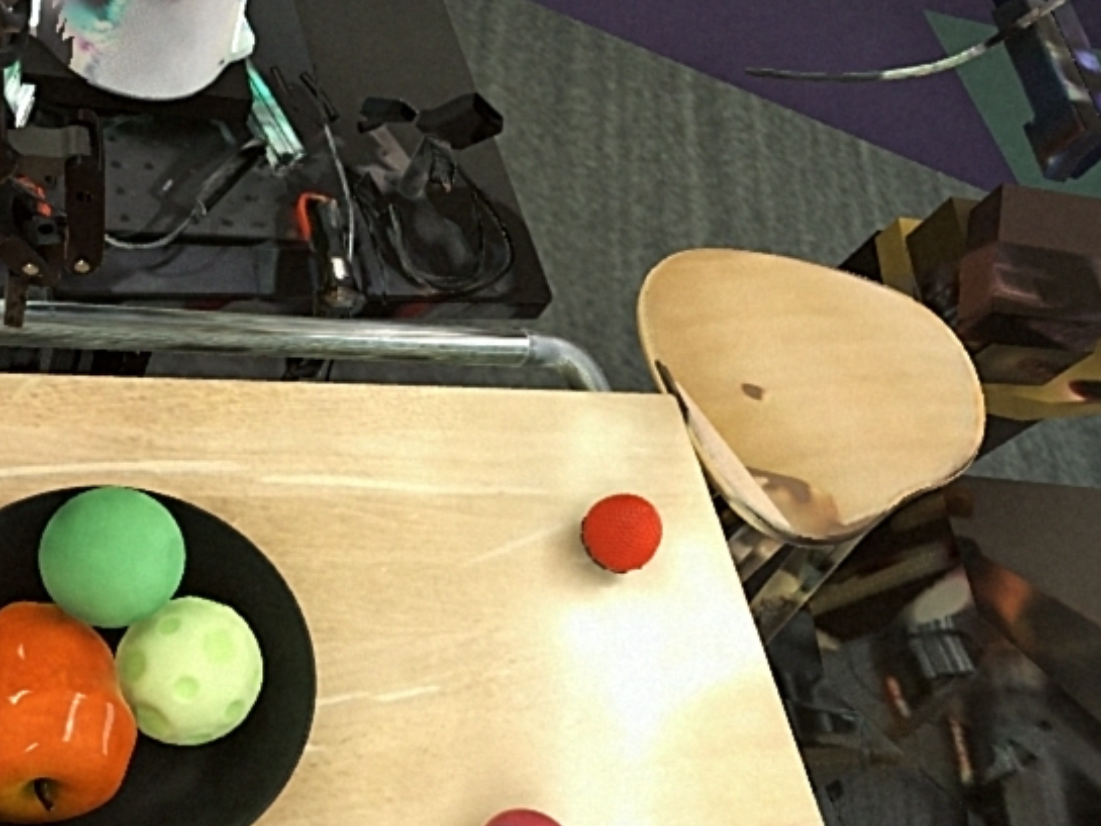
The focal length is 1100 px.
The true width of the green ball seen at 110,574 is 6 centimetres.
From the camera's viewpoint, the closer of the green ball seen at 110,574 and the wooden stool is the green ball.
